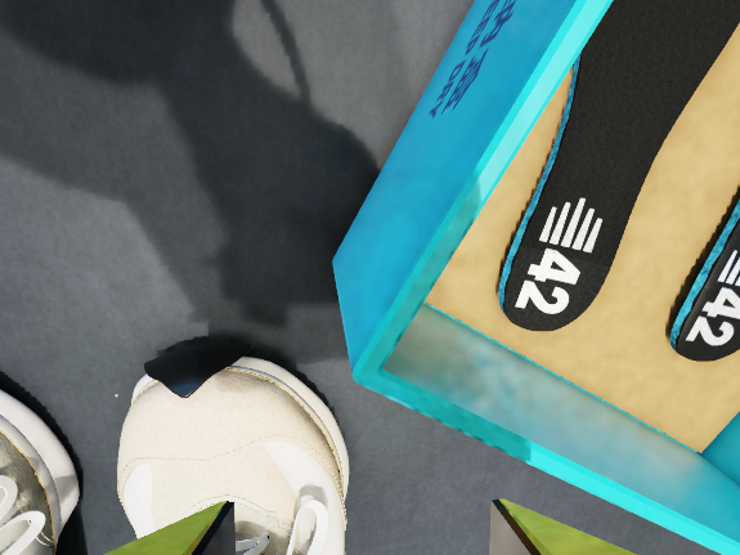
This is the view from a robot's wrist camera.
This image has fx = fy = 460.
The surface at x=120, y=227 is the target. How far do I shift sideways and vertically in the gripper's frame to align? Left by 4.7 inches / up by 3.7 inches.
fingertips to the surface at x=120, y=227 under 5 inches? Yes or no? No.
